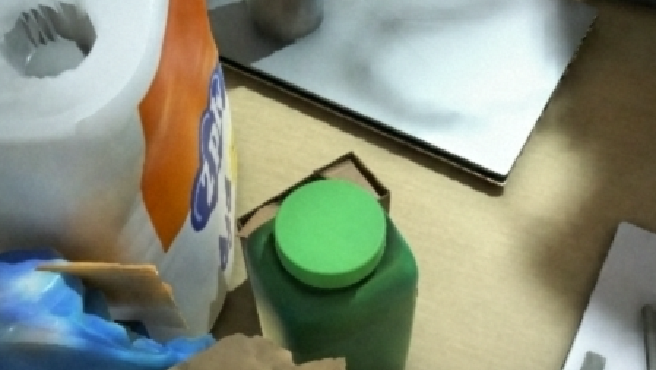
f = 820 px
Of the surface at (180,185) and the surface at (288,59), the camera is closer to the surface at (180,185).
The distance of the surface at (162,114) from the surface at (560,193) is about 389 mm.
Taking depth into account, the surface at (503,208) and the surface at (38,106) are 420 mm apart.
The camera sees the surface at (503,208) at a depth of 685 mm.
The camera is separated from the surface at (560,193) by 693 mm.
Between the surface at (38,106) and the surface at (316,223), the one more in the foreground is the surface at (38,106).
Relative to the camera, the surface at (162,114) sits at a depth of 431 mm.
A string stretched from the surface at (288,59) to the surface at (316,223) would measure 334 mm.
